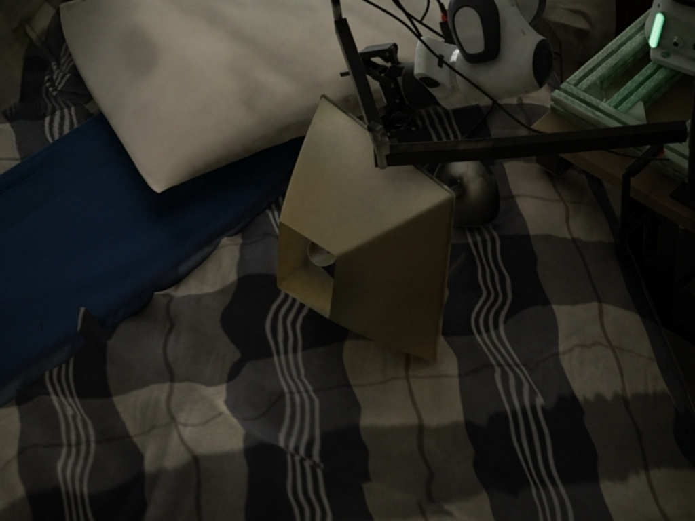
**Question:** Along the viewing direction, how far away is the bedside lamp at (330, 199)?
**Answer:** Around 2.85 metres.

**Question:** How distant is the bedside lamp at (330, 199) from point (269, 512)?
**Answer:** I get 0.44 metres.

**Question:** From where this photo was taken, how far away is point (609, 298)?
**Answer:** About 3.09 metres from the camera.

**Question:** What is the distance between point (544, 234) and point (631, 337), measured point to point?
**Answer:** Roughly 0.23 metres.

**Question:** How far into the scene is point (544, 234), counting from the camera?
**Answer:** 3.15 metres, roughly.

